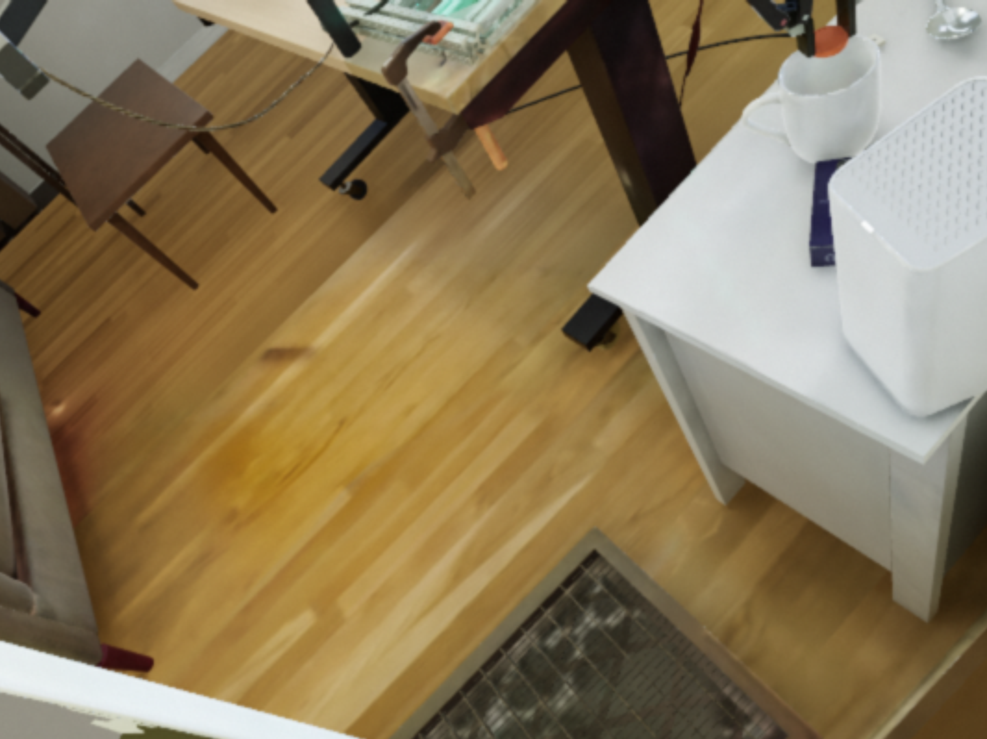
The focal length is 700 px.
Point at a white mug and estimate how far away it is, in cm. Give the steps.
Position in the image: (826, 106)
Opposite edges: (779, 68), (879, 122)
Apparent size = √((879 - 779)² + (122 - 68)²) = 114 px
True size ≈ 10.5 cm
Depth = focal length × true size / apparent size = 700 × 10.5 / 114 = 64.5 cm
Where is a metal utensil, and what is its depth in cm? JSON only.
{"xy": [956, 21], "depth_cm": 71.9}
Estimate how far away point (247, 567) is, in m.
1.640
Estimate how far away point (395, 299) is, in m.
1.889
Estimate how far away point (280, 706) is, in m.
1.403
